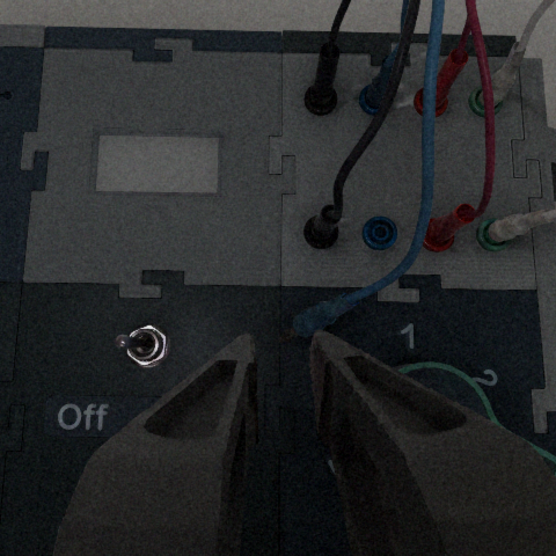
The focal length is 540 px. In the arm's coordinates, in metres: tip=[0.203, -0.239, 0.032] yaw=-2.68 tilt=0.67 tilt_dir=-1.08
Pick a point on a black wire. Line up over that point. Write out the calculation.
Black wire: pixel (409, 22)
Spot straight below the gripper: (273, 360)
Gap right in the image ≈ 0.028 m
Gap up in the image ≈ 0.077 m
Image right, in the arm's axes = (cos(yaw), sin(yaw)) = (cos(-2.68), sin(-2.68)) = (-0.895, -0.445)
Image up, in the arm's axes = (-sin(yaw), cos(yaw)) = (0.445, -0.895)
Move = gap right · image right + gap up · image up = 0.028 · (-0.895, -0.445) + 0.077 · (0.445, -0.895) = (0.009, -0.081) m
New position = tip + move = (0.203, -0.239) + (0.009, -0.081) = (0.212, -0.320) m
Distance to move = √(0.009² + (-0.081)²) = 0.081 m
Lined up before moving (within 0.02 m)? 0.081 ≥ 0.02, so no
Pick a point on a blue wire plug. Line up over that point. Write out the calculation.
Blue wire plug: pixel (341, 306)
Spot straight below the gripper: (273, 360)
Gap right in the image ≈ 0.021 m
Gap up in the image ≈ 0.017 m
Image right, in the arm's axes = (cos(yaw), sin(yaw)) = (cos(-2.68), sin(-2.68)) = (-0.895, -0.445)
Image up, in the arm's axes = (-sin(yaw), cos(yaw)) = (0.445, -0.895)
Move = gap right · image right + gap up · image up = 0.021 · (-0.895, -0.445) + 0.017 · (0.445, -0.895) = (-0.011, -0.025) m
New position = tip + move = (0.203, -0.239) + (-0.011, -0.025) = (0.192, -0.264) m
Distance to move = √((-0.011)² + (-0.025)²) = 0.027 m
Lined up before moving (within 0.02 m)? 0.027 ≥ 0.02, so no
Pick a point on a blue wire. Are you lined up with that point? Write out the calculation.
Blue wire: pixel (430, 94)
Spot straight below the gripper: (273, 360)
Gap right in the image ≈ 0.033 m
Gap up in the image ≈ 0.059 m
Image right, in the arm's axes = (cos(yaw), sin(yaw)) = (cos(-2.68), sin(-2.68)) = (-0.895, -0.445)
Image up, in the arm's axes = (-sin(yaw), cos(yaw)) = (0.445, -0.895)
Move = gap right · image right + gap up · image up = 0.033 · (-0.895, -0.445) + 0.059 · (0.445, -0.895) = (-0.003, -0.067) m
New position = tip + move = (0.203, -0.239) + (-0.003, -0.067) = (0.200, -0.306) m
Distance to move = √((-0.003)² + (-0.067)²) = 0.067 m
Lined up (within 0.02 m)? 0.067 ≥ 0.02, so no
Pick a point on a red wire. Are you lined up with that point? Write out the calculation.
Red wire: pixel (474, 23)
Spot straight below the gripper: (273, 360)
Gap right in the image ≈ 0.049 m
Gap up in the image ≈ 0.084 m
Image right, in the arm's axes = (cos(yaw), sin(yaw)) = (cos(-2.68), sin(-2.68)) = (-0.895, -0.445)
Image up, in the arm's axes = (-sin(yaw), cos(yaw)) = (0.445, -0.895)
Move = gap right · image right + gap up · image up = 0.049 · (-0.895, -0.445) + 0.084 · (0.445, -0.895) = (-0.006, -0.097) m
New position = tip + move = (0.203, -0.239) + (-0.006, -0.097) = (0.197, -0.336) m
Distance to move = √((-0.006)² + (-0.097)²) = 0.097 m
Lined up (within 0.02 m)? 0.097 ≥ 0.02, so no
